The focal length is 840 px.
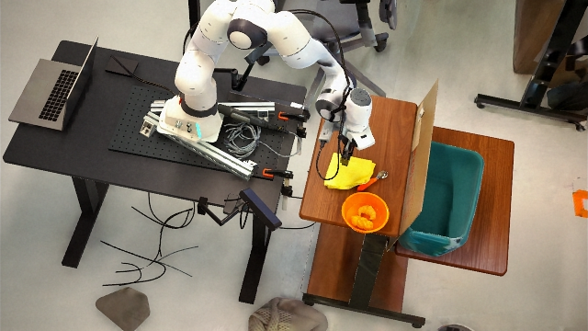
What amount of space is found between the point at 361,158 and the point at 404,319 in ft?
2.64

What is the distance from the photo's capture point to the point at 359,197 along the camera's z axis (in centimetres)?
291.8

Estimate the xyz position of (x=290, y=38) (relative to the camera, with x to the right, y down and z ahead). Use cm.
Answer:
(-1.0, -37.9, 250.4)

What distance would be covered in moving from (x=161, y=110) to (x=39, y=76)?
1.677 feet

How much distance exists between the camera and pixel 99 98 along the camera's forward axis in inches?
125.06

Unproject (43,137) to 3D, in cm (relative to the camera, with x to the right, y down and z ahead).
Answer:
(-91.2, -10.2, 306.1)

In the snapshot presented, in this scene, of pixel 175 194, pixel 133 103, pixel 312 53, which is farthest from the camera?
pixel 133 103

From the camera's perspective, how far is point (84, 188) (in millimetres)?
3531

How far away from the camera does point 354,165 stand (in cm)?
300.7

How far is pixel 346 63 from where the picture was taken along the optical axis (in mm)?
4140

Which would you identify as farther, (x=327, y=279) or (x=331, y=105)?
(x=327, y=279)

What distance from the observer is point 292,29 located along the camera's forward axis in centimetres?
249.8

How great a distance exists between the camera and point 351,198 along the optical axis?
9.520ft

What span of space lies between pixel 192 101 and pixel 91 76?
1.864 ft

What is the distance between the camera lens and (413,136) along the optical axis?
3.15 metres

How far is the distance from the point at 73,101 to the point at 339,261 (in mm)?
1306

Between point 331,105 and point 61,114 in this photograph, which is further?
point 61,114
